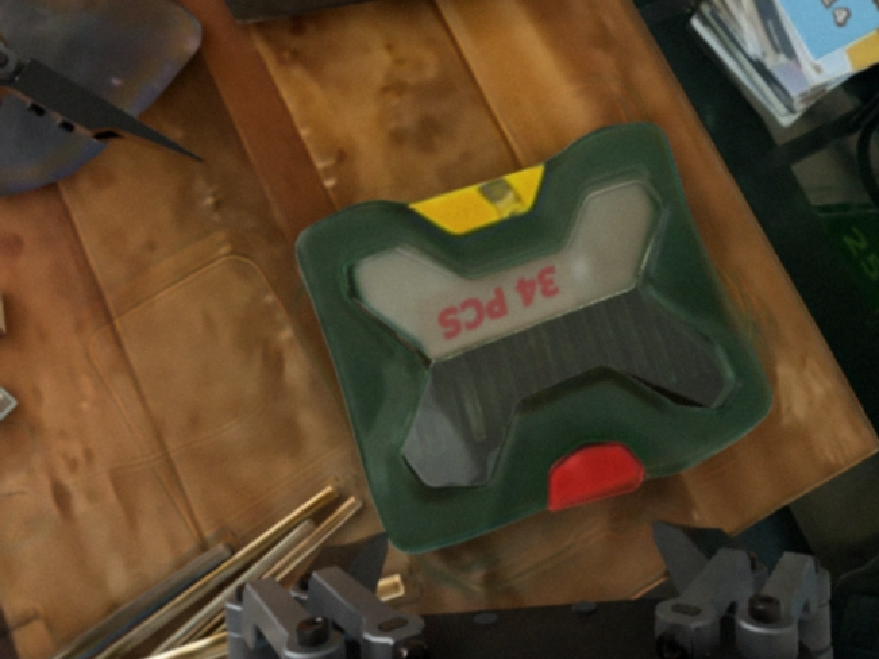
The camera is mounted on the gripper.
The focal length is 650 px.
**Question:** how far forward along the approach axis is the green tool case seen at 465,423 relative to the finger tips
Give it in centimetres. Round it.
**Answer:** 5 cm from the fingertips.

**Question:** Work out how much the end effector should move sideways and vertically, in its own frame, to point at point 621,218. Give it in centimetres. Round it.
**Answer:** You'd move 5 cm to the right and 12 cm up.

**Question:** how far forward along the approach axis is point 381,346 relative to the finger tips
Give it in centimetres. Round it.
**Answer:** 5 cm from the fingertips.

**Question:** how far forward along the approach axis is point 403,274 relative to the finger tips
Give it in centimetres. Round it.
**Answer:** 6 cm from the fingertips.

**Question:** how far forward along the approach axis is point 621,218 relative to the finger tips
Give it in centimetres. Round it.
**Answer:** 7 cm from the fingertips.

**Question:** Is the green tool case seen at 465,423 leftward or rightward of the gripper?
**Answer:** From what I can see, left.

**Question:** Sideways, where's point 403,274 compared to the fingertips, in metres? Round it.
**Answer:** From here, 0.05 m to the left.

